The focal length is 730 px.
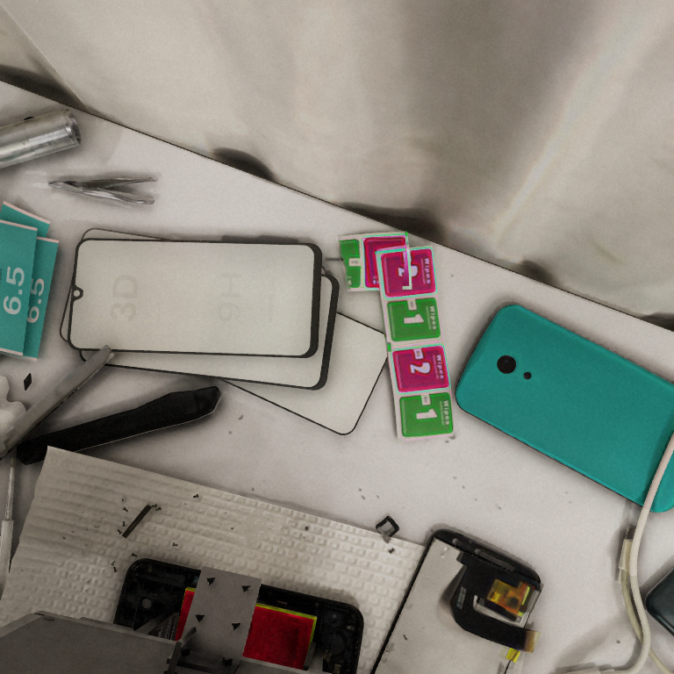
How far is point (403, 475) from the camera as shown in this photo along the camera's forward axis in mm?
434

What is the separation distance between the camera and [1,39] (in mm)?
457

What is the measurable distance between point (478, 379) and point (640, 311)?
110mm

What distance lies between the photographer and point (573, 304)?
1.458ft

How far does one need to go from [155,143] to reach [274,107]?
0.459ft

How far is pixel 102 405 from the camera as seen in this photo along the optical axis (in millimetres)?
449

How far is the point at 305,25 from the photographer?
26.9cm

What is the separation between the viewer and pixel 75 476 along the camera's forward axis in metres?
0.434

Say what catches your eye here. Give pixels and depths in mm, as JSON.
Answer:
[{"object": "screen protector", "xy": [299, 372], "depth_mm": 439}, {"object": "teal phone", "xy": [515, 394], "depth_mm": 427}, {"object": "white charging cables", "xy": [667, 452], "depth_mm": 413}, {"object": "teal card", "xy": [43, 284], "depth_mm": 457}]

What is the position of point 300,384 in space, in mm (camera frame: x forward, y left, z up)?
(437, 22, -29)

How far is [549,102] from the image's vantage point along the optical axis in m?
0.282

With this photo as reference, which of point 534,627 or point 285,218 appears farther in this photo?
point 285,218

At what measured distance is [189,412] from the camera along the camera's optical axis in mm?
436

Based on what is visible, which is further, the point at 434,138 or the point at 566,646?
the point at 566,646

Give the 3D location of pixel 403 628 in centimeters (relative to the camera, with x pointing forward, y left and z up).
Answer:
(41.5, -3.8, -16.6)

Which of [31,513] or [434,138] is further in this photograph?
[31,513]

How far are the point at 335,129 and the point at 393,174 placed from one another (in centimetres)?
6.3

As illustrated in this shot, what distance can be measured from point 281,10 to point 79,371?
26.1 centimetres
